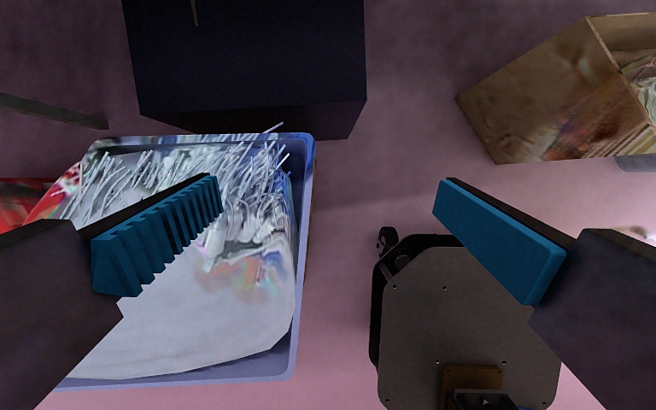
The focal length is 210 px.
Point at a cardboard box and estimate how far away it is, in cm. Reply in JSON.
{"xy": [527, 121], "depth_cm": 69.7}
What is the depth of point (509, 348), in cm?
62.0
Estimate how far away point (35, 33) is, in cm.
87.9
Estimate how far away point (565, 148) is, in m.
0.647
